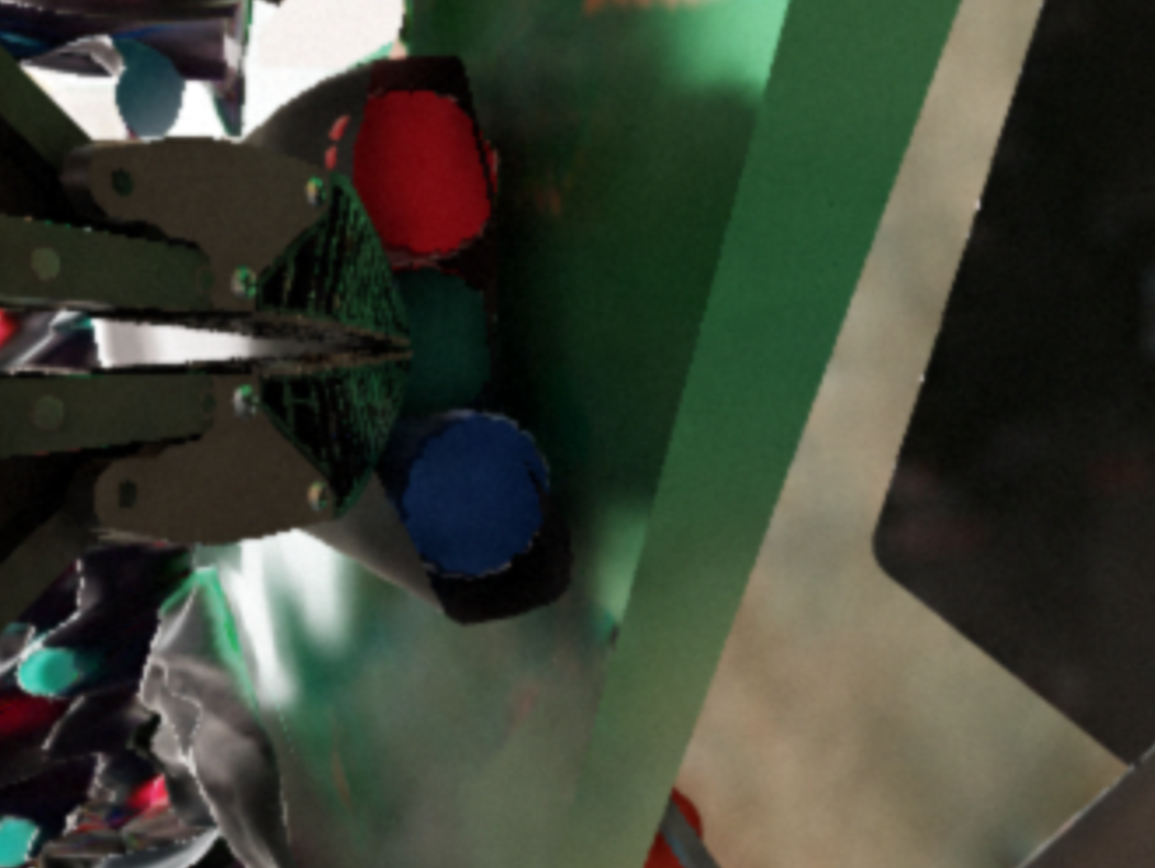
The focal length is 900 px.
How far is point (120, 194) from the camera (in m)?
0.104
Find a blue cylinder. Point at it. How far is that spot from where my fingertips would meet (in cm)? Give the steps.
Where the fingertips would meet: pixel (389, 348), depth: about 20.0 cm
Blue cylinder: pixel (442, 509), depth: about 19.5 cm
Forward = object depth - fingertip depth = 19.5 - 20.0 = -0.5 cm
Right of the fingertips: about 1.3 cm
Down from the fingertips: about 3.5 cm
Distance = sqrt(forward^2 + right^2 + down^2) = sqrt((-0.5)^2 + 1.3^2 + 3.5^2) = 3.8 cm
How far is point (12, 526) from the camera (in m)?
0.099
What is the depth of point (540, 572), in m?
0.210
